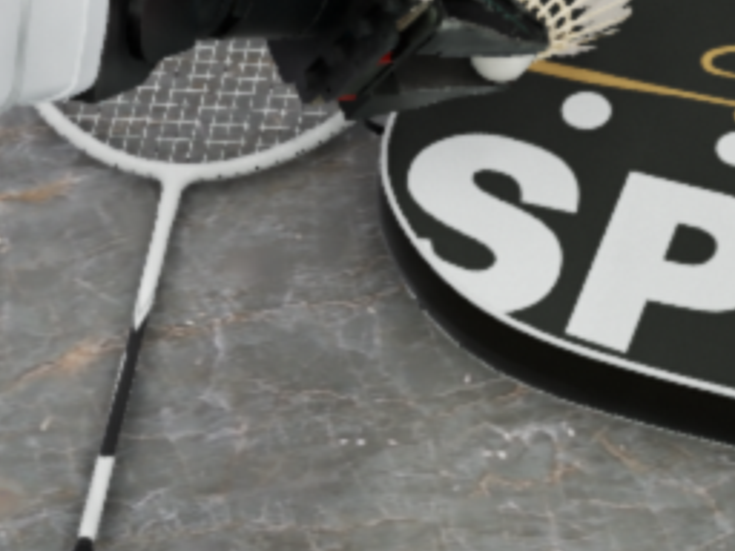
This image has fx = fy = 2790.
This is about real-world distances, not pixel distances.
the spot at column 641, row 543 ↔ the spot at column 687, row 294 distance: 0.4 ft.
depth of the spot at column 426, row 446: 3.9 ft.
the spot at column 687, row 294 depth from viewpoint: 3.9 ft.
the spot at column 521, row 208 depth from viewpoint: 4.0 ft.
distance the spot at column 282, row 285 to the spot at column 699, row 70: 0.7 ft.
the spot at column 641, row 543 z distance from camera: 3.8 ft.
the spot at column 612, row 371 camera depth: 3.8 ft.
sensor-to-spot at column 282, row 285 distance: 4.2 ft.
